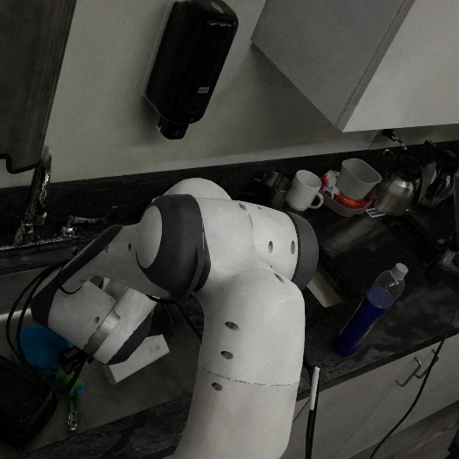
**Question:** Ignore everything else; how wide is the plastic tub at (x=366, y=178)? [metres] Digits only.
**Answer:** 0.11

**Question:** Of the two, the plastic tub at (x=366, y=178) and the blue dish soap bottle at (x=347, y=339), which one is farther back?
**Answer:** plastic tub

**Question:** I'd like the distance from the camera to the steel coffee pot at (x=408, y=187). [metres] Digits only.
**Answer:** 2.02

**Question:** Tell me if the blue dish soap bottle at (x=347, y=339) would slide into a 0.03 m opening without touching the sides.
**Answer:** No.

